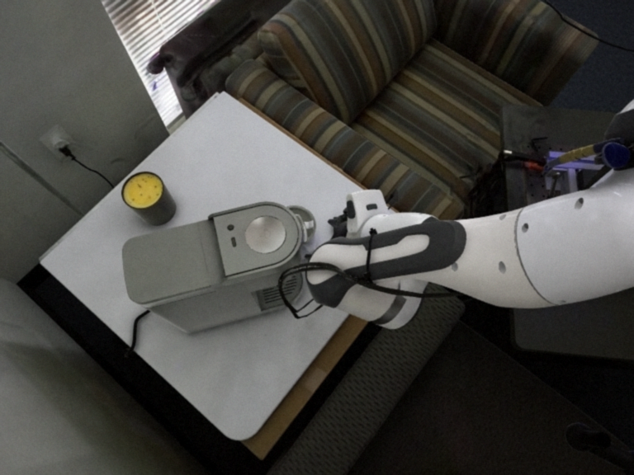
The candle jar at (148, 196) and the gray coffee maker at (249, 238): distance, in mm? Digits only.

370

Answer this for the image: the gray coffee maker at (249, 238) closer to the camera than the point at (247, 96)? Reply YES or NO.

YES

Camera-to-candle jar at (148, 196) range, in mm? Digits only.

948

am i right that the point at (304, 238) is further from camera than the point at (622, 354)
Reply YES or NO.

NO

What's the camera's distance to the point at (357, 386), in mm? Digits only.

959

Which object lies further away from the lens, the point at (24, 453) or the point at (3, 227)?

point at (3, 227)

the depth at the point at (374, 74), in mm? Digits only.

1351

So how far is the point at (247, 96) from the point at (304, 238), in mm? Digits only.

665

